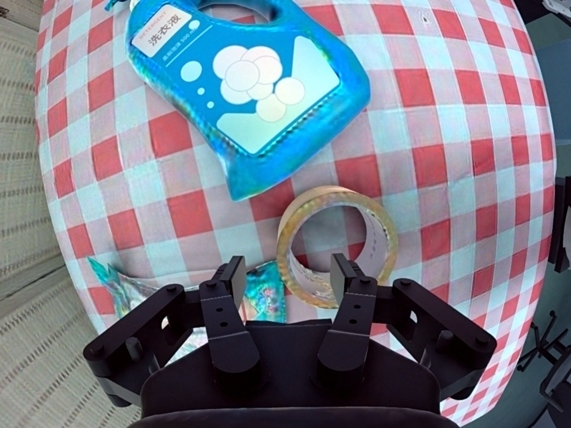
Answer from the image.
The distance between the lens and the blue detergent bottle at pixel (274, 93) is 160 mm.
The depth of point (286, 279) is 181 mm.
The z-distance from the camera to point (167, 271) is 235 mm.
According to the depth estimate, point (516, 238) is 232 mm from the camera.
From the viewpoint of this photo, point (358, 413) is 23 mm away.
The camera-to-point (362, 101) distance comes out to 164 mm.
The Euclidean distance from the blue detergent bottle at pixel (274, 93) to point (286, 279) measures 135 mm.
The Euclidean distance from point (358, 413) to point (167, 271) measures 253 mm.
